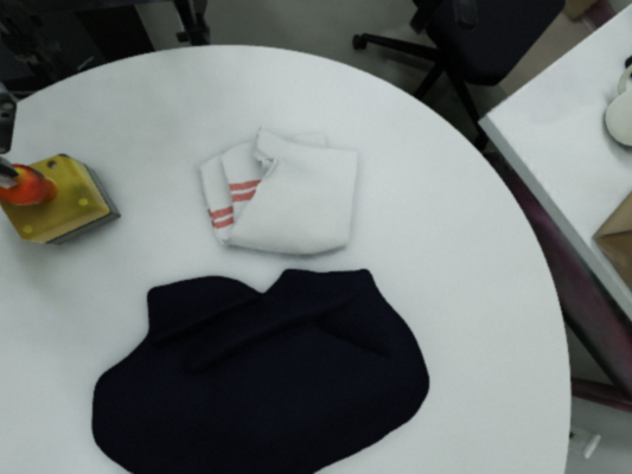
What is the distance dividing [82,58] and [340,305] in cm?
126.1

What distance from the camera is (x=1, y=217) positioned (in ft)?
1.239

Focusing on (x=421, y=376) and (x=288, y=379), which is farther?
(x=421, y=376)

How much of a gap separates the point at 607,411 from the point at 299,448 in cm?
89.8

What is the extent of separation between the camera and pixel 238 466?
320 millimetres

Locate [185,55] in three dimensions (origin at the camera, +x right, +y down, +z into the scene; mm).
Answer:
(-181, -256, 449)

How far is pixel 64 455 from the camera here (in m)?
0.347

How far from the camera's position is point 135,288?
1.266 feet

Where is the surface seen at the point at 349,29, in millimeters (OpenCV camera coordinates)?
(159, -946, 1395)

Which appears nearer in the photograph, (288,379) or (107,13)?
(288,379)

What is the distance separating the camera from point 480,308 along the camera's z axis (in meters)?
0.455

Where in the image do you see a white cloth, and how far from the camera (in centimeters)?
(317, 181), 40.2 centimeters

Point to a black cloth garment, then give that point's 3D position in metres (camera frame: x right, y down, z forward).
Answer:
(320, 372), at (0.007, 0.142, 0.323)

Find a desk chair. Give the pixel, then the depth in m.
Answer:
(471, 39), 0.898 m

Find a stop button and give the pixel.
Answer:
(55,192)

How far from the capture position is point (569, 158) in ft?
1.775

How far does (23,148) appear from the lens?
0.394 m

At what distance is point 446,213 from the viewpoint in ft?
1.554

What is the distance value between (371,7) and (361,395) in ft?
5.550

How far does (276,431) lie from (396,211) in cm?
32.1
